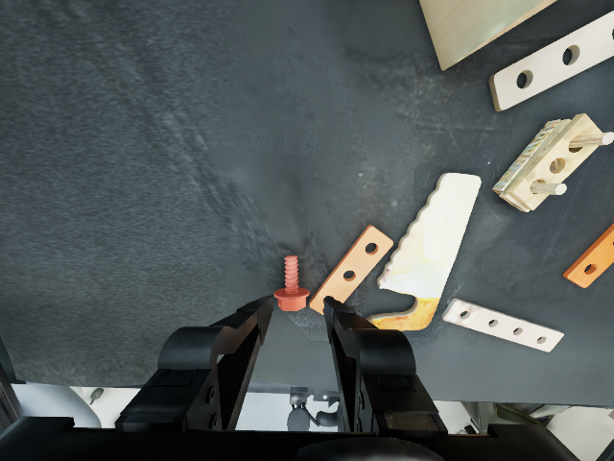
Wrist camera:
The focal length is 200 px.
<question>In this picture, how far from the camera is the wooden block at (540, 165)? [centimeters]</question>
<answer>About 16 centimeters</answer>
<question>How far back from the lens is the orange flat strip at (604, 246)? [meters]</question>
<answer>About 0.20 meters</answer>
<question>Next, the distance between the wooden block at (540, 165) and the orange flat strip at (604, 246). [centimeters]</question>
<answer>About 14 centimeters</answer>
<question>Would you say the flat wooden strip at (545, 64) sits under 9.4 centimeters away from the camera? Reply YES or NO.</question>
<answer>NO</answer>
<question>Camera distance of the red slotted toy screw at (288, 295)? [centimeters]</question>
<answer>About 19 centimeters</answer>
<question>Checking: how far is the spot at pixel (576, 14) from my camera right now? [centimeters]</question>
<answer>About 15 centimeters</answer>
